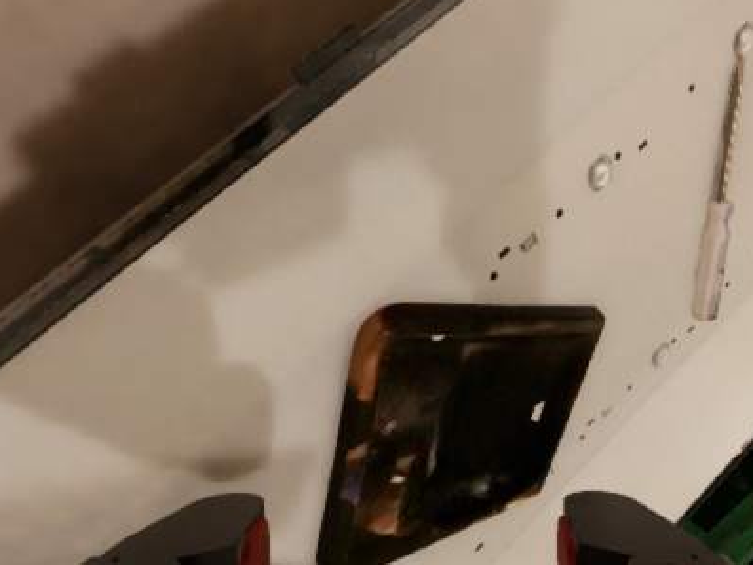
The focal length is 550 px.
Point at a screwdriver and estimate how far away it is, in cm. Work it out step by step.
Pixel: (708, 286)
Edge pixels: (703, 321), (741, 57)
Size in the image = sqrt((741 - 703)^2 + (321 - 57)^2) = 267 px
True size ≈ 16.1 cm
Depth = focal length * true size / size in the image = 550 * 16.1 / 267 = 33.2 cm
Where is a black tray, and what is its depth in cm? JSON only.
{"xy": [421, 487], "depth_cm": 30.5}
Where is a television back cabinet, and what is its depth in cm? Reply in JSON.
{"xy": [310, 99], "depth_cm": 16.3}
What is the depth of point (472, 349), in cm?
28.5
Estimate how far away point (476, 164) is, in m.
0.234
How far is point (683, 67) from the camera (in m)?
0.293
